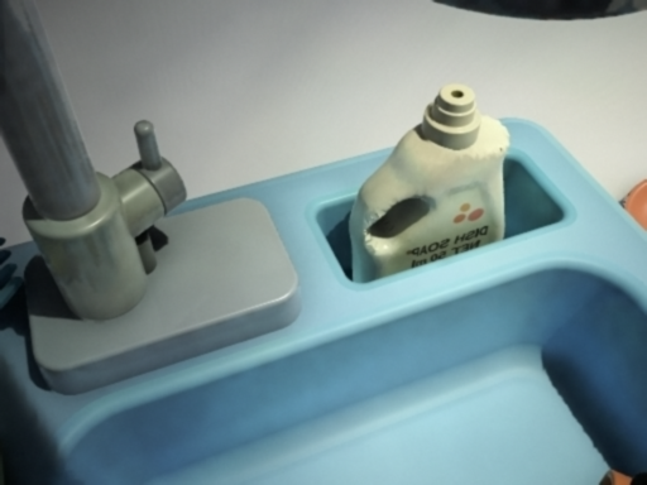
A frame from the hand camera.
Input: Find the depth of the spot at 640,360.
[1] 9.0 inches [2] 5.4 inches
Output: [1]
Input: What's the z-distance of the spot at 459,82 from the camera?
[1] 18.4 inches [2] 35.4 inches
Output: [1]
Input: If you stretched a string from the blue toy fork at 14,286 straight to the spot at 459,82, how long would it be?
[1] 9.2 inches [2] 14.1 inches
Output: [2]
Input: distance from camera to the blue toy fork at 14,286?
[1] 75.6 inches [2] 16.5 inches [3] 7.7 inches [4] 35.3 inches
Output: [3]
